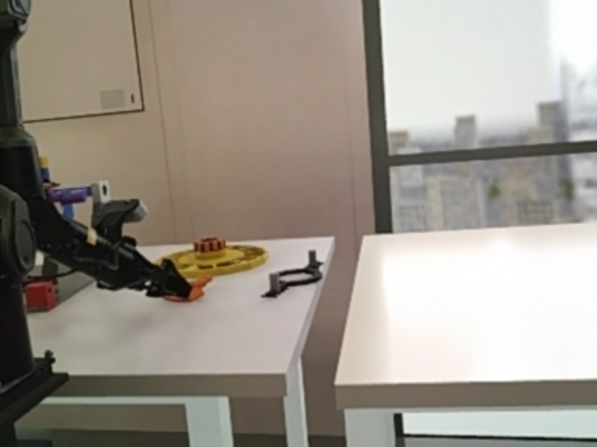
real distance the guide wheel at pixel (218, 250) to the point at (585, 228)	75.1 centimeters
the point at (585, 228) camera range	107.5 centimeters
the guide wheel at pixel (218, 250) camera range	99.1 centimeters
